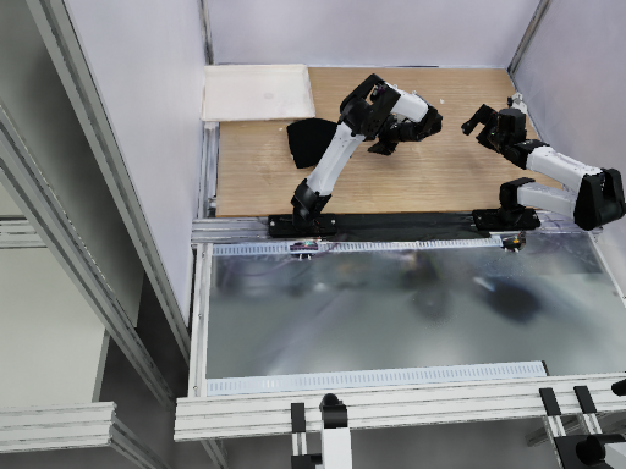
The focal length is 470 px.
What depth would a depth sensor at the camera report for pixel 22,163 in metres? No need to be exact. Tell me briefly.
It's about 0.7m away.
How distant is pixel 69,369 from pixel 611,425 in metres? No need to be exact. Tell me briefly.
I get 1.7m.
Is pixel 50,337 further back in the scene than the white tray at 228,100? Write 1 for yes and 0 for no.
0
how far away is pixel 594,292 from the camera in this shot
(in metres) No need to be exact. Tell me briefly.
It's 1.3m away.
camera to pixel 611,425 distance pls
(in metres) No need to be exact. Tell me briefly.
The camera is 1.6m from pixel 611,425.
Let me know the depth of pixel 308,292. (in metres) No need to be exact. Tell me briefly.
1.3m.
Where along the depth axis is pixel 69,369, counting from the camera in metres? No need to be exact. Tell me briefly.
About 1.1m from the camera.
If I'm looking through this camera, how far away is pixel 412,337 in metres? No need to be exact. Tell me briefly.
The depth is 1.2m.
